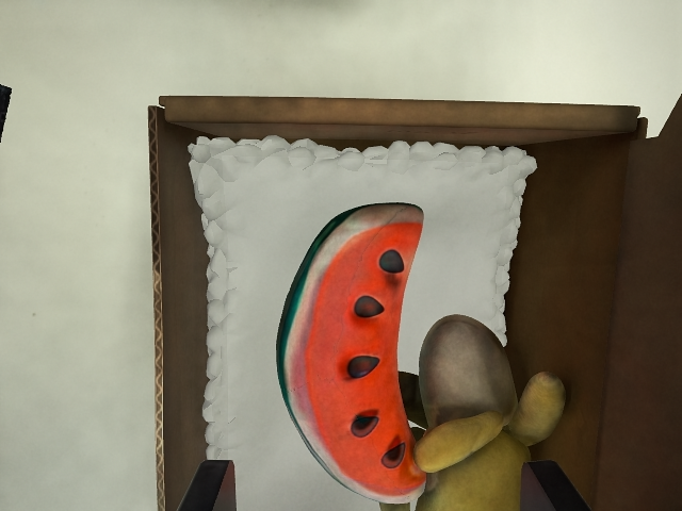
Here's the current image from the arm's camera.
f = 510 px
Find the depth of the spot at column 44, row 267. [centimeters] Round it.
About 28 centimeters.
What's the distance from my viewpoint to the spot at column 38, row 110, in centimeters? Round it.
About 27 centimeters.
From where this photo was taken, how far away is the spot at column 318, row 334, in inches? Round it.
About 8 inches.
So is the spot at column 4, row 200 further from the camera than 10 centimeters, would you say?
Yes.
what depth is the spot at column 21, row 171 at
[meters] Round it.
About 0.27 meters.
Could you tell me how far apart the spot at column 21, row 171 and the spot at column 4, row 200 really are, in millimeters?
About 19 millimeters.
